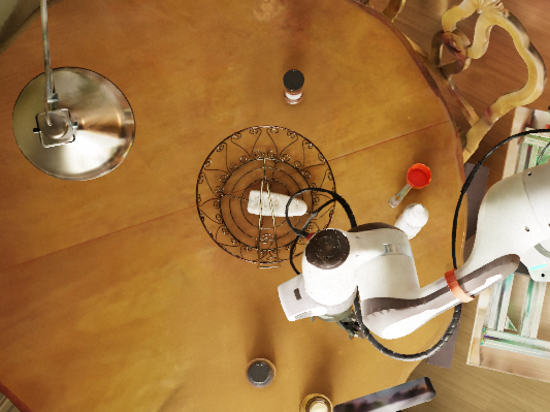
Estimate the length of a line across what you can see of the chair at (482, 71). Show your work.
Physical size ≈ 28.8 cm
Opposite edges: (449, 8), (504, 114)
Apparent size = √((504 - 449)² + (114 - 8)²) = 119 px
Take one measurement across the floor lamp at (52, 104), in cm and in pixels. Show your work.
Physical size ≈ 17.4 cm
Opposite edges: (14, 136), (93, 71)
Apparent size = √((93 - 14)² + (136 - 71)²) = 102 px
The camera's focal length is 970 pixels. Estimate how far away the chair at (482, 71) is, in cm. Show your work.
Depth = focal length · physical size / apparent size = 970 · 28.8 / 119 = 234.8 cm
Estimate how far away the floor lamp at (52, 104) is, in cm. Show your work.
Depth = focal length · physical size / apparent size = 970 · 17.4 / 102 = 165.5 cm
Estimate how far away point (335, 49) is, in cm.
225.9
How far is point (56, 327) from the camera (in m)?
2.129
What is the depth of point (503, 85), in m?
3.044
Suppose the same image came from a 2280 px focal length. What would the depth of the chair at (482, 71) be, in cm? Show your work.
Depth = focal length · physical size / apparent size = 2280 · 28.8 / 119 = 551.8 cm
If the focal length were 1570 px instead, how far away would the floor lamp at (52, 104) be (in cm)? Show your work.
Depth = focal length · physical size / apparent size = 1570 · 17.4 / 102 = 267.8 cm
